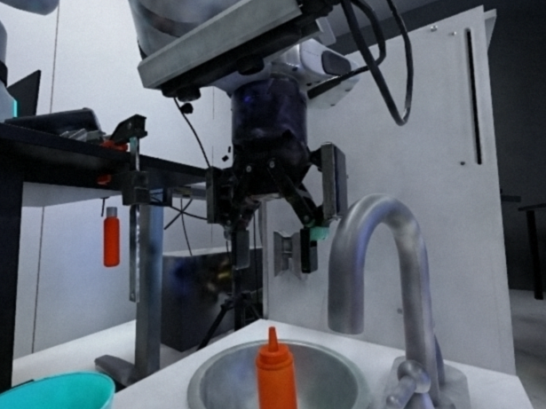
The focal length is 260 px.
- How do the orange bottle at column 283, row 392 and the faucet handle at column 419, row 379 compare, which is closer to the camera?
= faucet handle
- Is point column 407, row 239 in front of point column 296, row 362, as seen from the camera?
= Yep.
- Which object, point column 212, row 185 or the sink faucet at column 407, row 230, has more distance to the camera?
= point column 212, row 185
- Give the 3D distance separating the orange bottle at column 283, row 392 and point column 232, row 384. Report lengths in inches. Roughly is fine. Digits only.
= 3
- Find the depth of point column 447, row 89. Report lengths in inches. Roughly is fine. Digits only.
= 12
